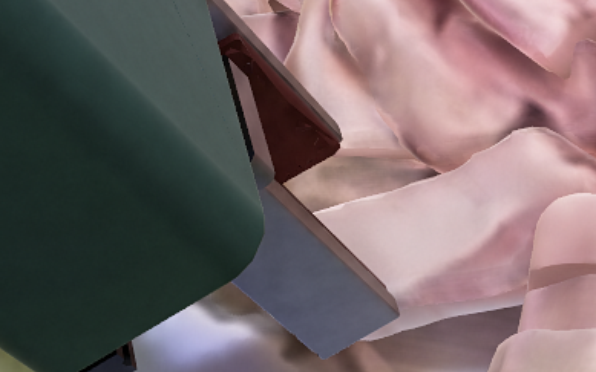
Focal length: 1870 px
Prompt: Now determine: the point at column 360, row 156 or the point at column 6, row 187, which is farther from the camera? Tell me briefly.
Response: The point at column 360, row 156, by depth.

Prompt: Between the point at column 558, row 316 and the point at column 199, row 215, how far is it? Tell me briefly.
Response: They're about 0.106m apart.

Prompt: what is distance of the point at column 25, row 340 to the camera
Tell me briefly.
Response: The camera is 0.262m from the point at column 25, row 340.

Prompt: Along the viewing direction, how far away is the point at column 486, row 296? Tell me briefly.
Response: Estimated at 0.366m.

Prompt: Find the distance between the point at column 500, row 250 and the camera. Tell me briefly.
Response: It's about 0.368m away.

